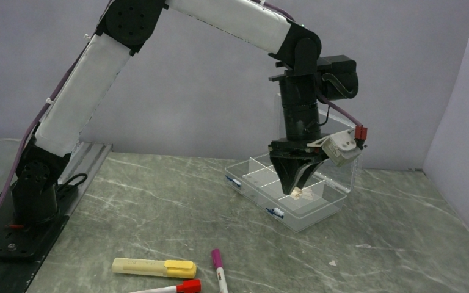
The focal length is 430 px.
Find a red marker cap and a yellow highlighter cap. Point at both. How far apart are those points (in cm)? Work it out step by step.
Red marker cap: pixel (189, 285), depth ≈ 59.2 cm
Yellow highlighter cap: pixel (177, 270), depth ≈ 61.7 cm
Offset across the image ≈ 2.4 cm
Depth offset = 61.7 - 59.2 = 2.5 cm
Distance = √(offset across the image² + depth offset²) = √(2.4² + 2.5²) = 3.5 cm
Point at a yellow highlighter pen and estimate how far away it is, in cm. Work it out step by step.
Position in the image: (152, 265)
Edge pixels: (112, 264), (167, 268)
Span in the image = √((167 - 112)² + (268 - 264)²) = 55 px
True span ≈ 7.8 cm
Depth = focal length · true span / span in the image = 430 · 7.8 / 55 = 61.0 cm
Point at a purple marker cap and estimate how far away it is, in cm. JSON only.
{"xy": [217, 254], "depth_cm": 65.7}
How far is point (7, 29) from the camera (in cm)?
87.6
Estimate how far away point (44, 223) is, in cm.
68.4
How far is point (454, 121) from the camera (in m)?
0.908
